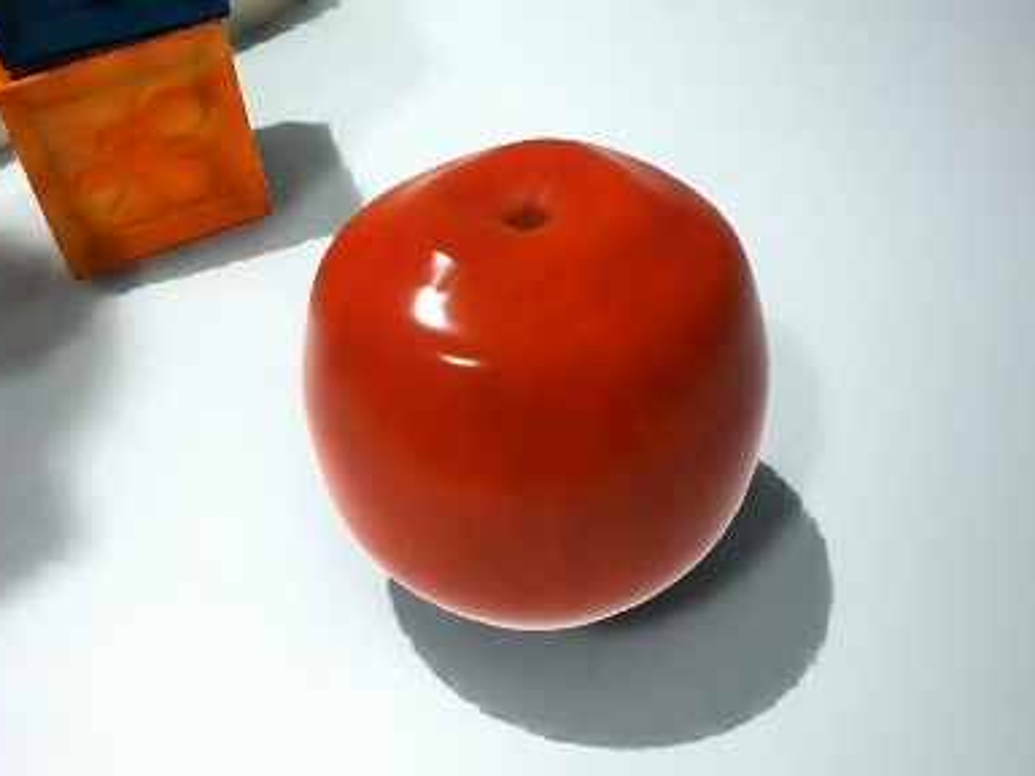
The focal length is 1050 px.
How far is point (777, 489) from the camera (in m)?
0.200
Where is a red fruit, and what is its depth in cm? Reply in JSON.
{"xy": [489, 472], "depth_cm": 13.7}
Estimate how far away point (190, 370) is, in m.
0.243
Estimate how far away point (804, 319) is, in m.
0.233
